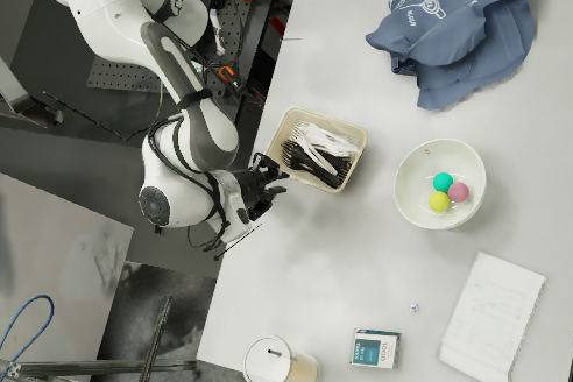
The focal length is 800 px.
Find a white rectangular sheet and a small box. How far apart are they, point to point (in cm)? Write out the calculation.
White rectangular sheet: pixel (486, 352), depth ≈ 142.8 cm
Small box: pixel (366, 354), depth ≈ 152.1 cm
Gap in the image plane ≈ 20.6 cm
Depth gap = 152.1 - 142.8 = 9.3 cm
Distance = √(gap in the image plane² + depth gap²) = √(20.6² + 9.3²) = 22.6 cm
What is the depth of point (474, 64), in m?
1.596
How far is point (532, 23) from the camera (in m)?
1.548
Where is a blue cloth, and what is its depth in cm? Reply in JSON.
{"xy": [485, 47], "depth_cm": 158.9}
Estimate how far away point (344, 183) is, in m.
1.612
